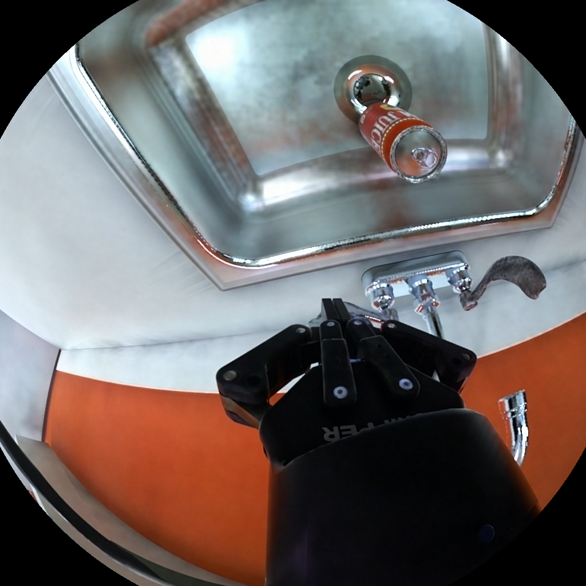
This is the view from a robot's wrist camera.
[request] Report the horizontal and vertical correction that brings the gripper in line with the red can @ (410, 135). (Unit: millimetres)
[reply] 60 millimetres to the right, 140 millimetres up.
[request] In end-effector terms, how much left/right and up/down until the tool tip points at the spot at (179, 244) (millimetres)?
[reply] 145 millimetres to the left, 45 millimetres up.
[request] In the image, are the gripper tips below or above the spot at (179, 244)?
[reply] Below.
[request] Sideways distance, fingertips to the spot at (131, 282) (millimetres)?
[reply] 253 millimetres to the left.
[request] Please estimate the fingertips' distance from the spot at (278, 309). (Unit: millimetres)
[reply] 156 millimetres.
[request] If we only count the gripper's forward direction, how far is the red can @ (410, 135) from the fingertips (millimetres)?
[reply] 8 millimetres.
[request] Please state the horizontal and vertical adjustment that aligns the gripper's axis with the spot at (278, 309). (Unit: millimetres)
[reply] 50 millimetres to the left, 64 millimetres down.
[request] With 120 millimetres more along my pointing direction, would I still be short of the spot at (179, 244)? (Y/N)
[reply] N.
